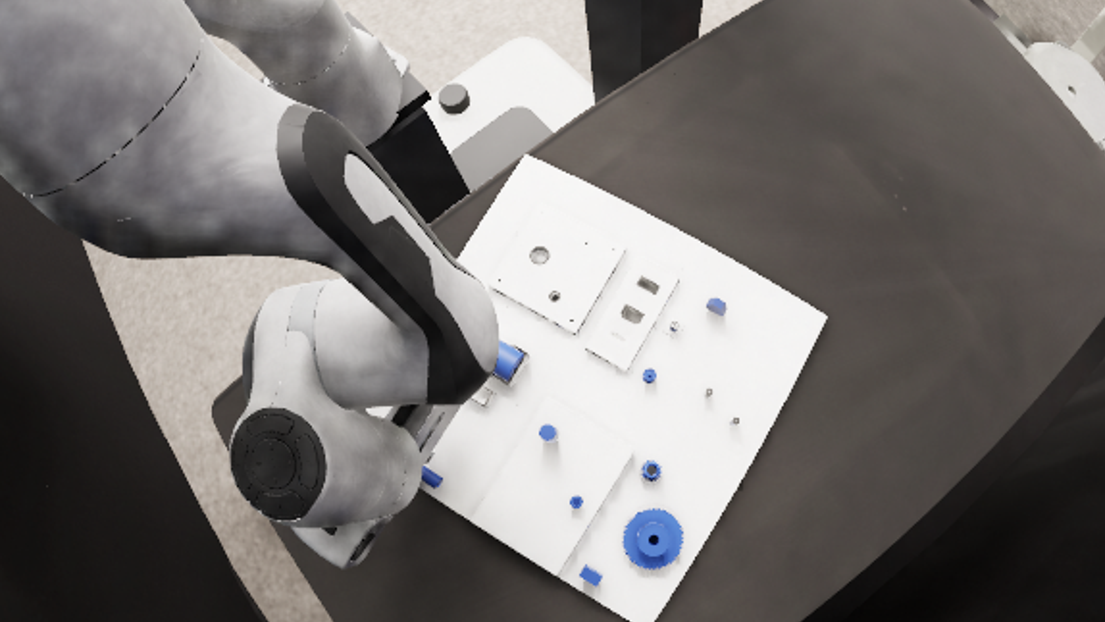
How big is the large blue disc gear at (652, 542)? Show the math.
Real span ≈ 6.2 cm
Edge pixels: (652, 508), (652, 570)
Apparent span = 570 − 508 = 62 px
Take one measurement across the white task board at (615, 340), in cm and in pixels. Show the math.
Real span ≈ 38.1 cm
Edge pixels: (500, 539), (680, 231)
Apparent span = √((680 − 500)² + (539 − 231)²) = 357 px
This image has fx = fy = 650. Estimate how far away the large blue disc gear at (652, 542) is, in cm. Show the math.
Depth = focal length × real span ÷ apparent span = 650 × 6.2 ÷ 62 = 65.0 cm
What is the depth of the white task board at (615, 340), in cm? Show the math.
Depth = focal length × real span ÷ apparent span = 650 × 38.1 ÷ 357 = 69.4 cm
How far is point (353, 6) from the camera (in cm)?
169.8
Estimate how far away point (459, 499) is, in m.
0.682
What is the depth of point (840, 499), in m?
0.609
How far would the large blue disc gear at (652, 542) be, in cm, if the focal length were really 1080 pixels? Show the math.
Depth = focal length × real span ÷ apparent span = 1080 × 6.2 ÷ 62 = 108.0 cm
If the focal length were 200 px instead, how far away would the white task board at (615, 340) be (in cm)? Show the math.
Depth = focal length × real span ÷ apparent span = 200 × 38.1 ÷ 357 = 21.3 cm
